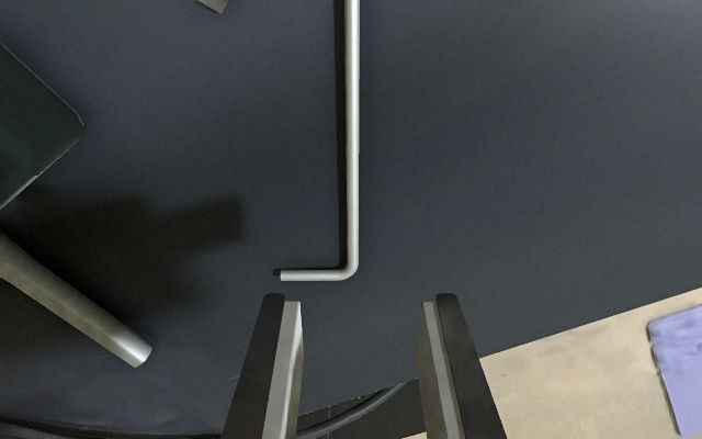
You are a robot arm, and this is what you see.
Query: Does the silver metal rod @ <31, 279> lie on the left-hand or right-hand side of the gripper?
1) left
2) right
Result: 1
Query: Estimate the left/right move needed to align the gripper with point <524, 138>.
1) right 5.6 cm
2) left 5.6 cm
Result: 1
Query: Find which of point <165, 255> and the thin dark cable @ <369, 402> is closer to the robot's fingertips.
1) point <165, 255>
2) the thin dark cable @ <369, 402>
Result: 1
Query: How far to the left or right of where the gripper is pointing is point <79, 173>?
1) left 9.6 cm
2) right 9.6 cm
Result: 1
Query: The silver metal rod @ <31, 279> is how far from the camera?
1) 18.0 cm
2) 46.7 cm
3) 29.0 cm
Result: 1
